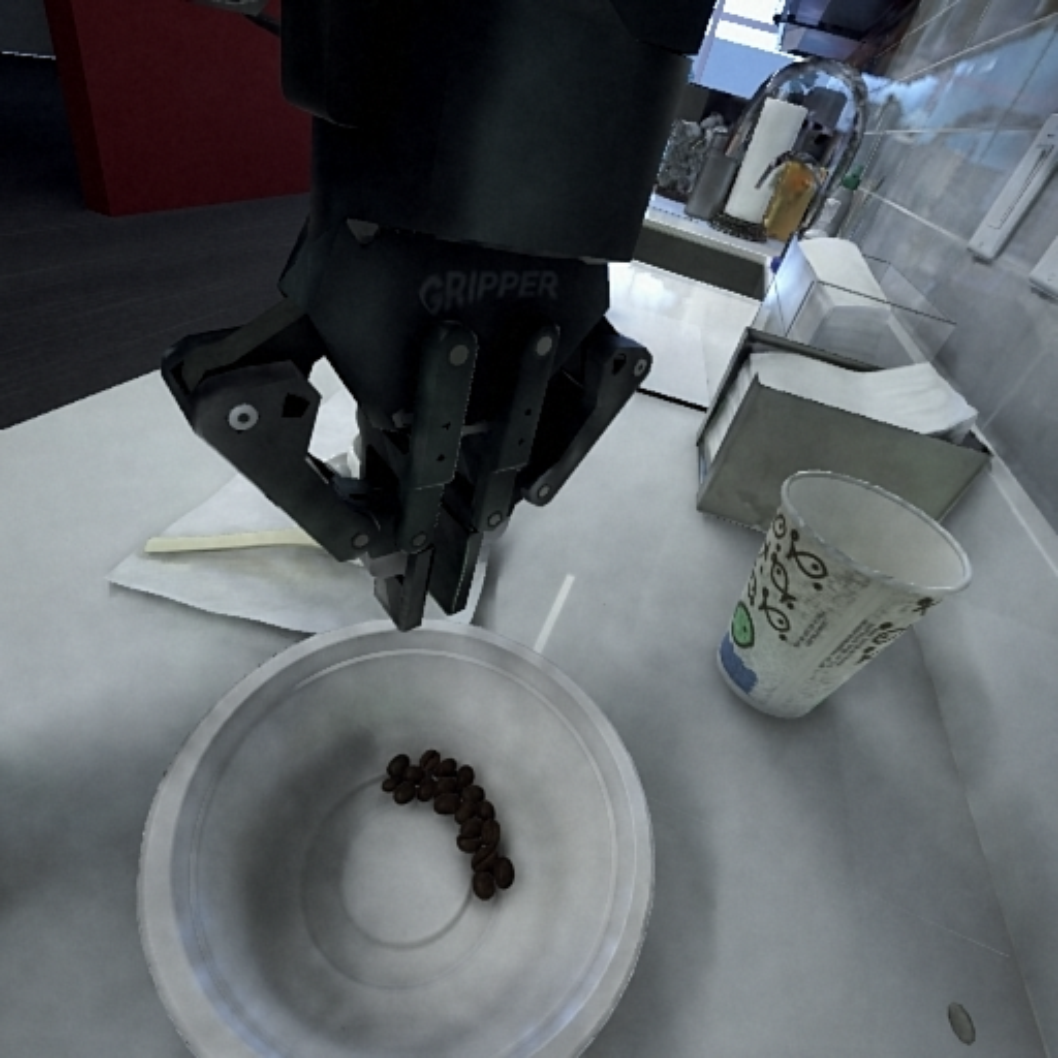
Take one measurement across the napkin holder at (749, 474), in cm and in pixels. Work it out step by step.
True span ≈ 22.0 cm
Edge pixels: (706, 414), (964, 493)
Apparent span = √((964 − 706)² + (493 − 414)²) = 270 px
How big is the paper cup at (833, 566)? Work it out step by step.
True span ≈ 12.9 cm
Edge pixels: (717, 658), (913, 504)
Apparent span = √((913 − 717)² + (658 − 504)²) = 249 px
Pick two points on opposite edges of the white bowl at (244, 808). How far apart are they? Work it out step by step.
True span ≈ 15.2 cm
Edge pixels: (143, 837), (652, 837)
Apparent span = 652 − 143 = 509 px
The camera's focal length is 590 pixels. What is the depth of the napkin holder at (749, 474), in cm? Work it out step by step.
Depth = focal length × true span ÷ apparent span = 590 × 22.0 ÷ 270 = 48.1 cm
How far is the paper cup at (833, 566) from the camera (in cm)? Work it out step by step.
Depth = focal length × true span ÷ apparent span = 590 × 12.9 ÷ 249 = 30.6 cm
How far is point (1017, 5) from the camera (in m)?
0.752
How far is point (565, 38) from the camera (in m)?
0.089
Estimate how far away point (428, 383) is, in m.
0.132
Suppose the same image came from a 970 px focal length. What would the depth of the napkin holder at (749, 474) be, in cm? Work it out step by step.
Depth = focal length × true span ÷ apparent span = 970 × 22.0 ÷ 270 = 79.0 cm
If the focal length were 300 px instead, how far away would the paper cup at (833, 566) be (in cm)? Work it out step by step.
Depth = focal length × true span ÷ apparent span = 300 × 12.9 ÷ 249 = 15.5 cm
